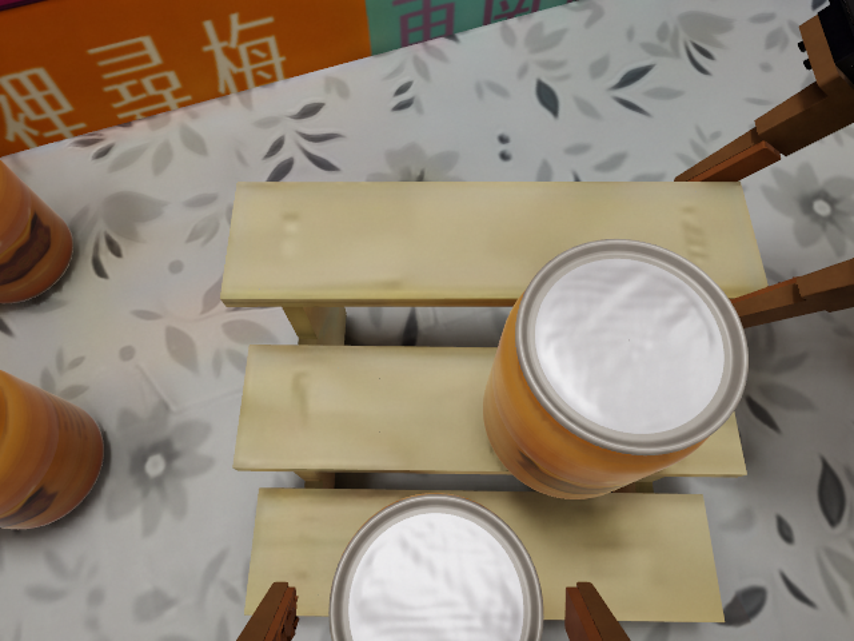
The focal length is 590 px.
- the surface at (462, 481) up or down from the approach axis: Down
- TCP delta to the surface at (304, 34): Left by 84 mm, up by 250 mm, forward by 260 mm
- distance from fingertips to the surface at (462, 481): 150 mm
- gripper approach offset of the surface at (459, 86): 276 mm
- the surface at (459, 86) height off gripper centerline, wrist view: Up by 221 mm
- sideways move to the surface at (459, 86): Right by 22 mm
